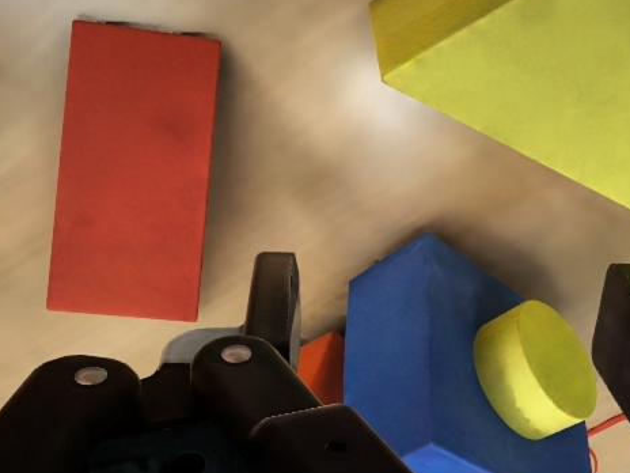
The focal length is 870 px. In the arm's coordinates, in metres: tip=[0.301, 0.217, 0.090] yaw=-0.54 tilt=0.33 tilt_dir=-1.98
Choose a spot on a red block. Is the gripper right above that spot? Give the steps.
Red block: at (110, 117)
Where the gripper would land: (395, 59)
Offset right in the image ≈ -0.073 m
Offset up in the image ≈ -0.008 m
Image right, in the arm's axes = (cos(yaw), sin(yaw)) = (cos(-0.54), sin(-0.54)) = (0.858, -0.514)
Image up, in the arm's axes = (-sin(yaw), cos(yaw)) = (0.514, 0.858)
Move = offset right × image right + offset up × image up = -0.073 × (0.858, -0.514) + (-0.008) × (0.514, 0.858) = (-0.067, 0.031) m
Goal = tip + move = (0.301, 0.217) + (-0.067, 0.031) = (0.234, 0.248) m
Length of the move = √((-0.067)² + 0.031²) = 0.074 m
Lined up (within 0.02 m)? 0.074 ≥ 0.02, so no
